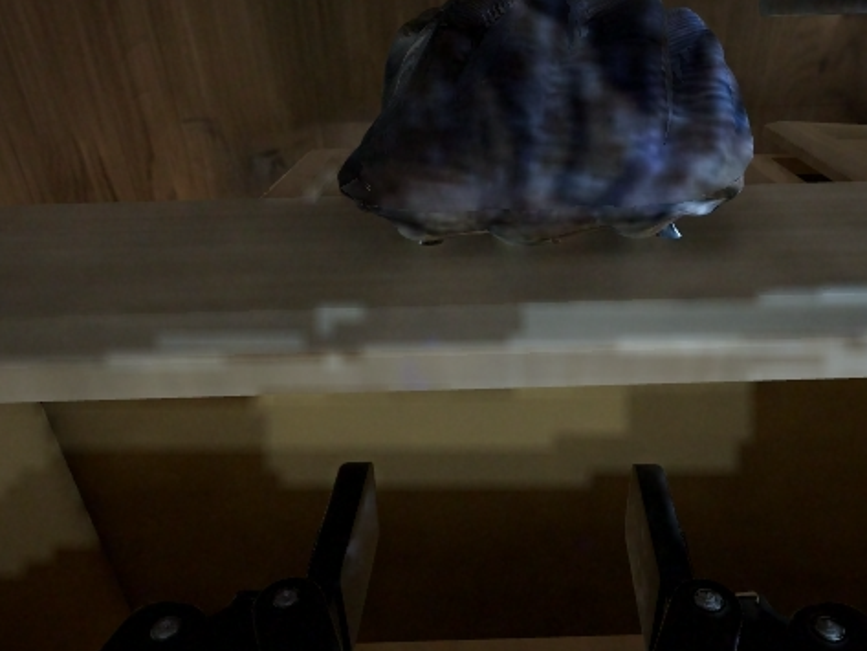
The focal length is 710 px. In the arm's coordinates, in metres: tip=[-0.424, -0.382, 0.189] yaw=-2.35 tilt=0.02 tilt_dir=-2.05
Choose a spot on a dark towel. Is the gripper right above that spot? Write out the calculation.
Dark towel: pixel (633, 98)
Going straight down, the gripper lands at: (500, 281)
Offset right in the picture ≈ 0.038 m
Offset up in the picture ≈ 0.074 m
Picture right, in the arm's axes = (cos(yaw), sin(yaw)) = (cos(-2.35), sin(-2.35)) = (-0.703, -0.711)
Picture up, in the arm's axes = (-sin(yaw), cos(yaw)) = (0.711, -0.703)
Move = offset right × picture right + offset up × picture up = 0.038 × (-0.703, -0.711) + 0.074 × (0.711, -0.703) = (0.026, -0.079) m
Target = tip + move = (-0.424, -0.382) + (0.026, -0.079) = (-0.398, -0.461) m
Length of the move = √(0.026² + (-0.079)²) = 0.083 m
Lined up (within 0.02 m)? 0.083 ≥ 0.02, so no
